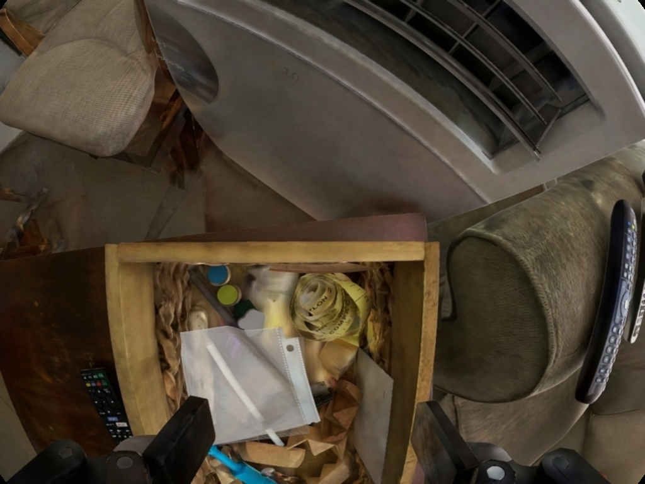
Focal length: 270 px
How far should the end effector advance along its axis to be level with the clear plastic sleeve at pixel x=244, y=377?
4.6 in
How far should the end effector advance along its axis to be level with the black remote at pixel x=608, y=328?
1.9 in
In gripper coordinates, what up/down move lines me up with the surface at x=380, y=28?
9.1 in up
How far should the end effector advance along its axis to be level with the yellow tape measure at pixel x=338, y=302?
4.6 in
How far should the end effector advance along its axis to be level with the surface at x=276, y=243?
1.7 in
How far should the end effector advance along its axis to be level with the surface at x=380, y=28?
3.0 in
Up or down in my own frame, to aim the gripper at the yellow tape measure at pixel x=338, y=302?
up
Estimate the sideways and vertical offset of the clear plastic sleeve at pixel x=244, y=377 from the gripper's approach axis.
2.5 in left; 2.1 in down
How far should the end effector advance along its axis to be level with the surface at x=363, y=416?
5.0 in
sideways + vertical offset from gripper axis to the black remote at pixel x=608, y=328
10.4 in right; 0.5 in down
